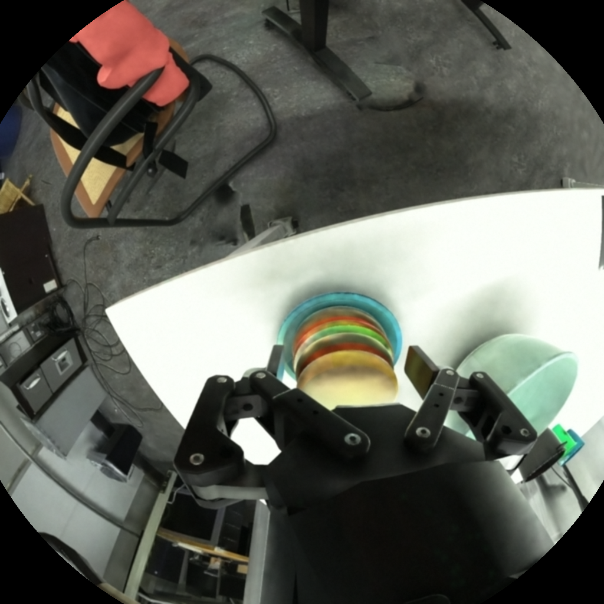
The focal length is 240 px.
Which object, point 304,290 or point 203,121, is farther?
point 203,121

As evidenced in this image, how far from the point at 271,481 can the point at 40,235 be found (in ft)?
6.09

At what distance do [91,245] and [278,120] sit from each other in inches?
45.49

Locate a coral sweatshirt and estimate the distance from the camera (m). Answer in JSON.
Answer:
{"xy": [163, 96], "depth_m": 0.249}

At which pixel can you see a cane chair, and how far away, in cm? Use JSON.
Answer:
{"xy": [76, 164], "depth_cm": 21.9}

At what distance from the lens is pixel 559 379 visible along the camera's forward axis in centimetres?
13.9

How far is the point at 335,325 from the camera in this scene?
149 mm

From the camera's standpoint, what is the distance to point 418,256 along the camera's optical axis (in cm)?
16.3

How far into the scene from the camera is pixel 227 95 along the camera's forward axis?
68.7 centimetres

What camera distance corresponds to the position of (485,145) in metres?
0.70

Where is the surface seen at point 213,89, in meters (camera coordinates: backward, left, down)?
(-0.671, 0.360, -0.866)

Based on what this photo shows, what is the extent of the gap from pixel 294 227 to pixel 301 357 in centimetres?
77.9

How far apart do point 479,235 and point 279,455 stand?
201 mm

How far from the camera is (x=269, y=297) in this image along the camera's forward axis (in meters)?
0.18

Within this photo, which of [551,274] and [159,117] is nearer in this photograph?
[551,274]

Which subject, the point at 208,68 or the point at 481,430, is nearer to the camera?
the point at 481,430

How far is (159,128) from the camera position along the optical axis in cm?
35.0

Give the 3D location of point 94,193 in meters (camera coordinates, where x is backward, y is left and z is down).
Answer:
(-0.426, 0.551, -0.289)

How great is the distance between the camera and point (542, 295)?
6.65 inches
